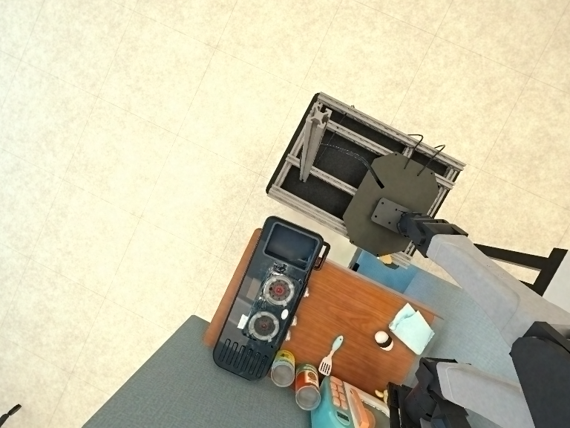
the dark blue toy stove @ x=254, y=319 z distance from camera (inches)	23
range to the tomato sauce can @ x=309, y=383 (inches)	21
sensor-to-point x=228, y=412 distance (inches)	19
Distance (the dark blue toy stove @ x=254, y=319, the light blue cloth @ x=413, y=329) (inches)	18
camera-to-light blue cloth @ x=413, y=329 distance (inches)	23
